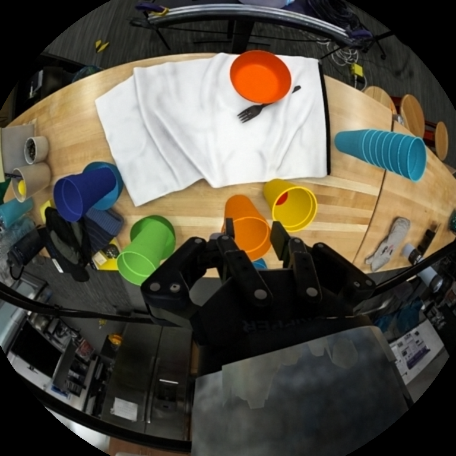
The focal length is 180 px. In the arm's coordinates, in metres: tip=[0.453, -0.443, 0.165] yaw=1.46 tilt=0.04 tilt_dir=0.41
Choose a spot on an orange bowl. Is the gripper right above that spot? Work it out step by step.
Orange bowl: pixel (257, 72)
Spot straight below the gripper: (233, 176)
Error right in the image ≈ 0.032 m
Error up in the image ≈ 0.245 m
Image right, in the arm's axes = (cos(yaw), sin(yaw)) = (cos(1.46), sin(1.46)) = (0.111, 0.994)
Image up, in the arm's axes = (-sin(yaw), cos(yaw)) = (-0.994, 0.111)
Move = error right · image right + error up · image up = 0.032 · (0.111, 0.994) + 0.245 · (-0.994, 0.111) = (-0.240, 0.059) m
Goal = tip + move = (0.453, -0.443) + (-0.240, 0.059) = (0.213, -0.384) m
Length of the move = √((-0.240)² + 0.059²) = 0.247 m
Lined up (within 0.02 m)? 0.247 ≥ 0.02, so no
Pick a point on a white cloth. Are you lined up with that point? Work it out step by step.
White cloth: pixel (199, 101)
Spot straight below the gripper: (233, 176)
Error right in the image ≈ -0.083 m
Error up in the image ≈ 0.163 m
Image right, in the arm's axes = (cos(yaw), sin(yaw)) = (cos(1.46), sin(1.46)) = (0.111, 0.994)
Image up, in the arm's axes = (-sin(yaw), cos(yaw)) = (-0.994, 0.111)
Move = error right · image right + error up · image up = -0.083 · (0.111, 0.994) + 0.163 · (-0.994, 0.111) = (-0.171, -0.064) m
Goal = tip + move = (0.453, -0.443) + (-0.171, -0.064) = (0.282, -0.507) m
Length of the move = √((-0.171)² + (-0.064)²) = 0.183 m
Lined up (within 0.02 m)? 0.183 ≥ 0.02, so no
